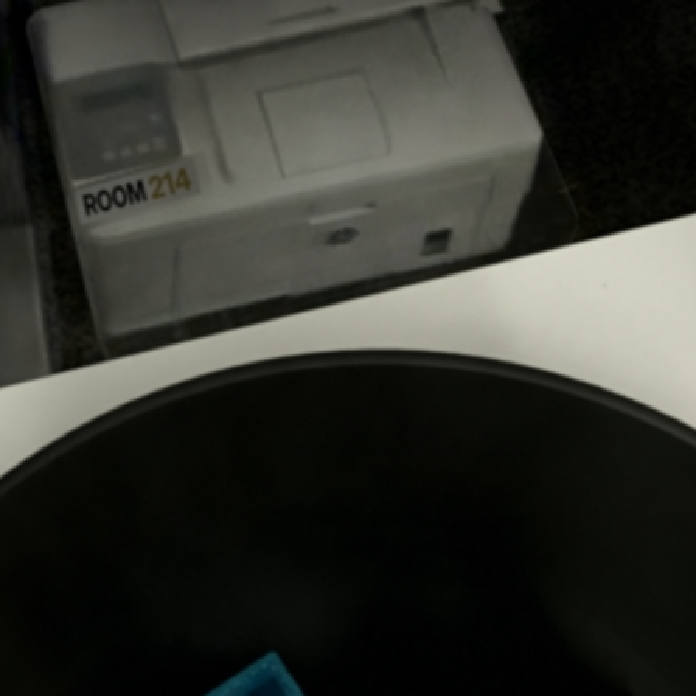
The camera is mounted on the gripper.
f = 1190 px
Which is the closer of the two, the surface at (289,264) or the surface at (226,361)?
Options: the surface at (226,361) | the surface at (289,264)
the surface at (226,361)
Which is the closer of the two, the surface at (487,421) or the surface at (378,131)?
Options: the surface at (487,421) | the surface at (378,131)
the surface at (487,421)
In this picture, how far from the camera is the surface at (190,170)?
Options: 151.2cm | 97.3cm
97.3cm
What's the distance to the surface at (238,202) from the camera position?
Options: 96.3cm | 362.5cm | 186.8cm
96.3cm
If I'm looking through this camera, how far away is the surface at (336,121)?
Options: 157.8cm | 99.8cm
99.8cm
